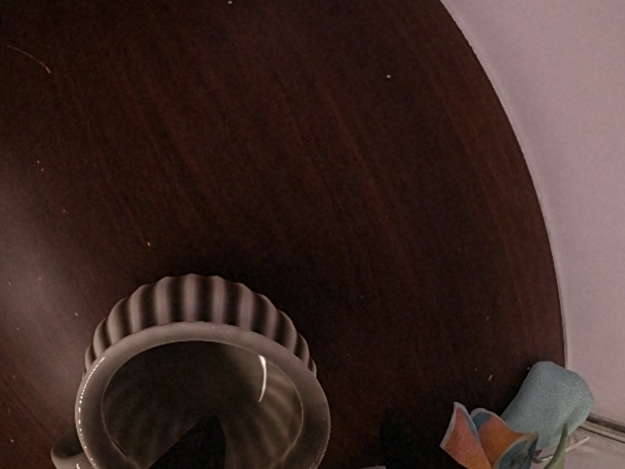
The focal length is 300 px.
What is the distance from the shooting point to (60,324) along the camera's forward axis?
120mm

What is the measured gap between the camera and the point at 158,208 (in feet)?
0.466

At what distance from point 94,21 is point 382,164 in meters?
0.213

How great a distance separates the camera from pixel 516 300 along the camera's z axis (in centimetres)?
25.0

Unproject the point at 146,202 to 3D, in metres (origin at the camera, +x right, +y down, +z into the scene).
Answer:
(-0.085, -0.016, 0.140)

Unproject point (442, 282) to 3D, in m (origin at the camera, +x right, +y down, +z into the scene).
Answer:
(0.096, 0.036, 0.210)

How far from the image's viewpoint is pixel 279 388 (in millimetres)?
147

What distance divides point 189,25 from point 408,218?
190 millimetres

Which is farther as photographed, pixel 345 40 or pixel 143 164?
pixel 345 40

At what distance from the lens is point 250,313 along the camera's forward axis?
0.101 metres

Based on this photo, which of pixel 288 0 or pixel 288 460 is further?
pixel 288 0

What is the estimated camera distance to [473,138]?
228 millimetres

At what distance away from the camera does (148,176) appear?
5.51 inches

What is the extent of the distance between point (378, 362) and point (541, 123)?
11.86 inches

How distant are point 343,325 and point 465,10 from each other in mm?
347

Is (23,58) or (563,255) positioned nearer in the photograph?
(23,58)

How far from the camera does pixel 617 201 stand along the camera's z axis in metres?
0.209

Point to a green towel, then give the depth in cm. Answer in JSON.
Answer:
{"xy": [565, 430], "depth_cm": 17.4}
